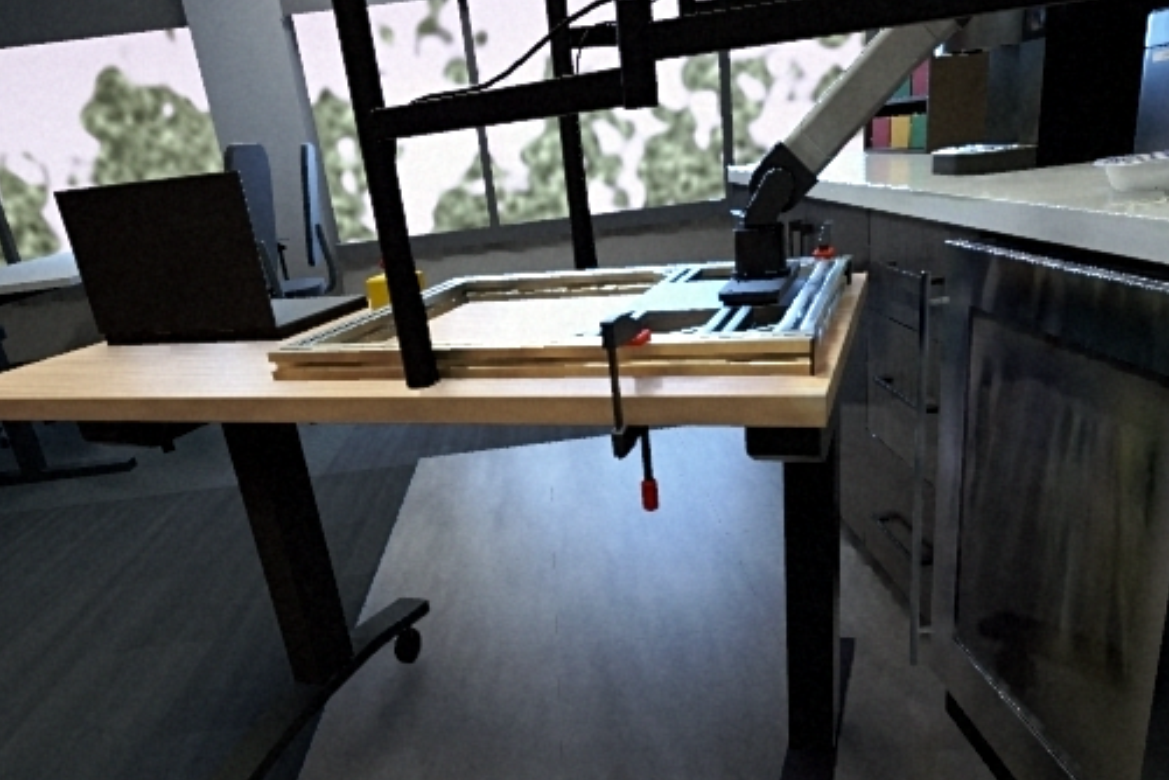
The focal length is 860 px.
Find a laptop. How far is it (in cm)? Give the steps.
Position in the image: (218, 293)
Edge pixels: (202, 173), (222, 343)
Apparent span = √((222 - 202)² + (343 - 173)²) = 171 px
Actual span ≈ 24.4 cm
Depth = focal length · actual span / apparent span = 860 · 24.4 / 171 = 122.7 cm
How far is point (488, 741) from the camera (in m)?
1.58
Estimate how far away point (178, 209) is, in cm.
123.9
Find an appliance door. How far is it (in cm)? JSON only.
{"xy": [1051, 631], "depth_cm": 108.1}
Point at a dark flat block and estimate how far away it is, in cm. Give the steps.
Position in the image: (997, 162)
Edge pixels: (931, 159), (1036, 159)
Apparent span = 1036 - 931 = 105 px
Actual span ≈ 18.5 cm
Depth = focal length · actual span / apparent span = 860 · 18.5 / 105 = 151.5 cm
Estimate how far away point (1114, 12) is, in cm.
140.9
